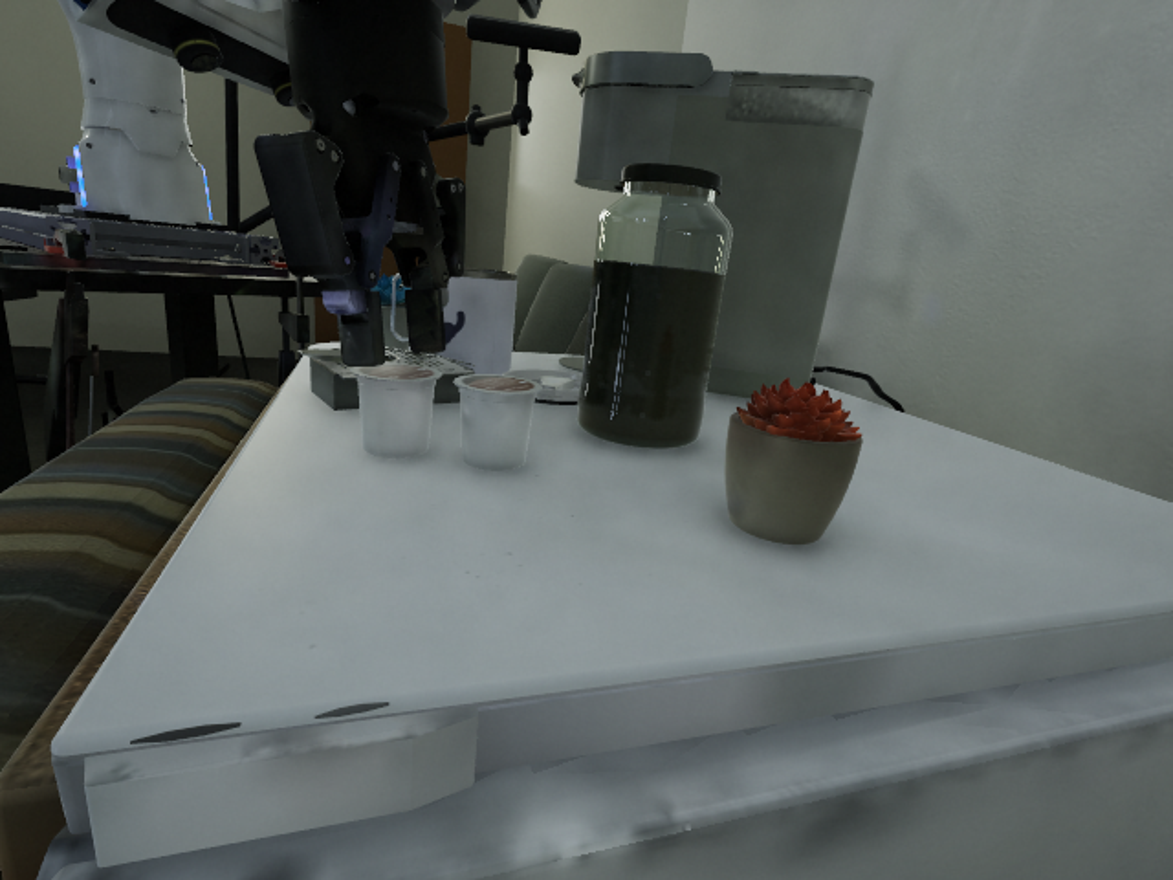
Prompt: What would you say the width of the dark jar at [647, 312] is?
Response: around 8.8 cm

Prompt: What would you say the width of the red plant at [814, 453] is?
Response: around 5.7 cm

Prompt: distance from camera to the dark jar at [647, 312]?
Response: around 38.1 cm

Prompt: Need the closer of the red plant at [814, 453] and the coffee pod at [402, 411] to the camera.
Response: the red plant

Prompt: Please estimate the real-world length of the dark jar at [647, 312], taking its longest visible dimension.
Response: around 16.7 cm

